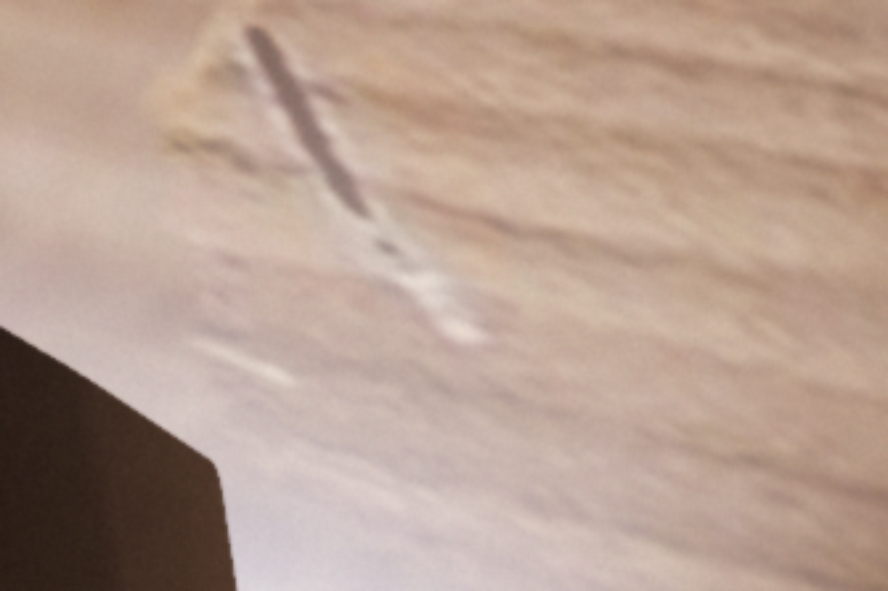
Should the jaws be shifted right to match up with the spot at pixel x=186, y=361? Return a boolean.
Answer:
False
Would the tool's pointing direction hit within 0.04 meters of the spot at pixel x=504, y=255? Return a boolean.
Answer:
True
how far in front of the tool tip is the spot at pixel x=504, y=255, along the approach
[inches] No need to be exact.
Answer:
Approximately 3 inches
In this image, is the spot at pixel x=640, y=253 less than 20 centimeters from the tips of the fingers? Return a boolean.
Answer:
True
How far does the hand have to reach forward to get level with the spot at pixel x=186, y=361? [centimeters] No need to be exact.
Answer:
Approximately 7 centimeters
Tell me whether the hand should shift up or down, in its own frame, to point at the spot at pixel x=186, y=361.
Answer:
Down
